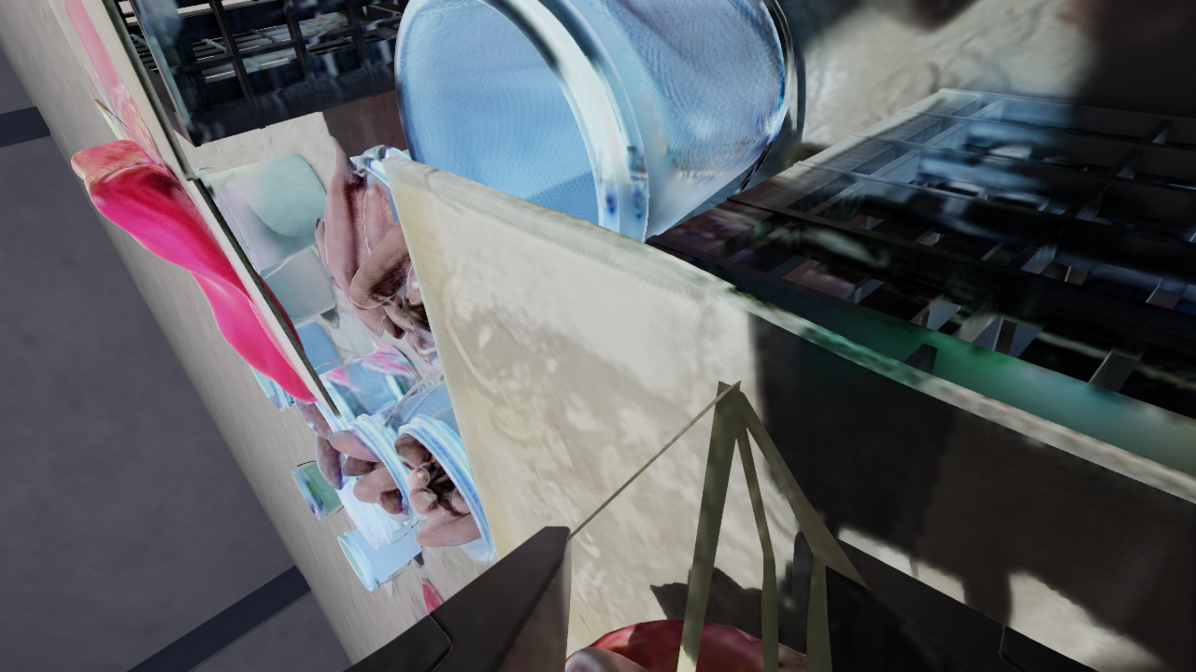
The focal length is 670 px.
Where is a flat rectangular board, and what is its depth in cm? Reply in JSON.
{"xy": [116, 65], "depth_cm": 58.9}
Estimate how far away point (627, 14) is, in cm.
37.6
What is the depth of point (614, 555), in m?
0.260
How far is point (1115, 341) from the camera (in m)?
0.198
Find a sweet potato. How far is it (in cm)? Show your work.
Pixel: (394, 269)
Opposite edges: (368, 257), (403, 286)
Apparent size = √((403 − 368)² + (286 − 257)²) = 45 px
True size ≈ 4.0 cm
Distance from the camera = focal length × true size ÷ apparent size = 670 × 4.0 ÷ 45 = 59.6 cm
